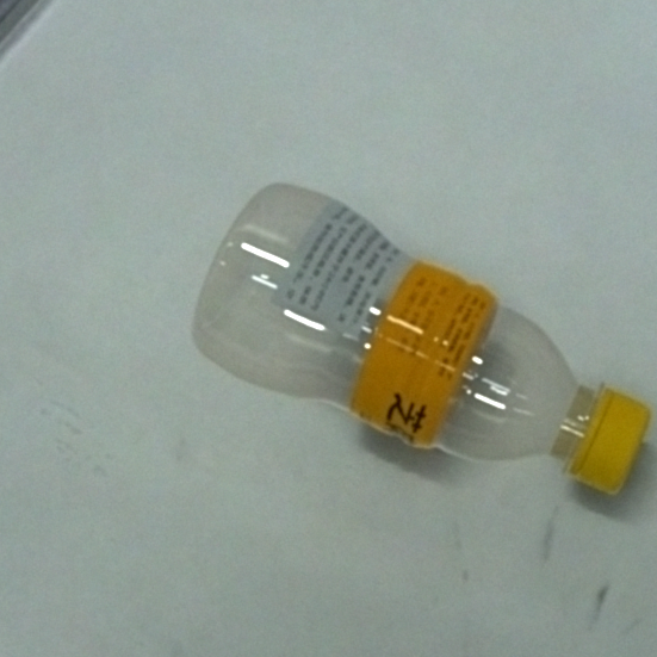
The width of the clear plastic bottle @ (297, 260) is 5.5cm.
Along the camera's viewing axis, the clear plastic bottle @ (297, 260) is 48.8cm out.
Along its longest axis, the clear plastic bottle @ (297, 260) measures 13.3cm.
